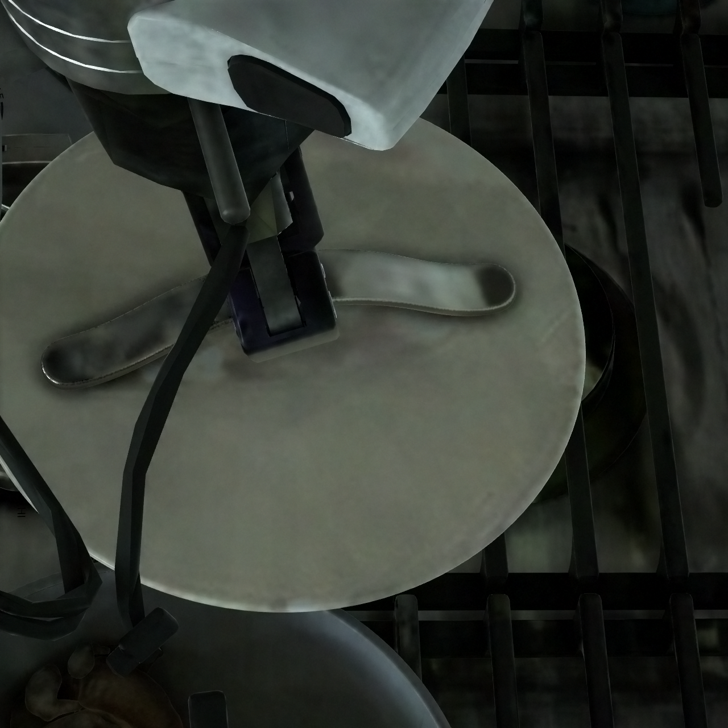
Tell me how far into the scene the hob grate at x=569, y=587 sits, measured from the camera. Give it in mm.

Estimated at 969 millimetres.

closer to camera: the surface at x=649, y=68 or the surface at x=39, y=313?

the surface at x=39, y=313

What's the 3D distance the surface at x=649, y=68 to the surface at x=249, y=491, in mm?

Roughly 410 millimetres in a straight line.

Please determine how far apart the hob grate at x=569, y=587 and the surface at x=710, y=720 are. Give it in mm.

Estimated: 81 millimetres.

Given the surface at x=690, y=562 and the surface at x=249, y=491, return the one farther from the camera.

That would be the surface at x=690, y=562.

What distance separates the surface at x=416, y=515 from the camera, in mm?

Somewhere near 774 millimetres.

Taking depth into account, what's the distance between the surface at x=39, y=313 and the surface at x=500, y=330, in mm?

Best guess: 151 millimetres.

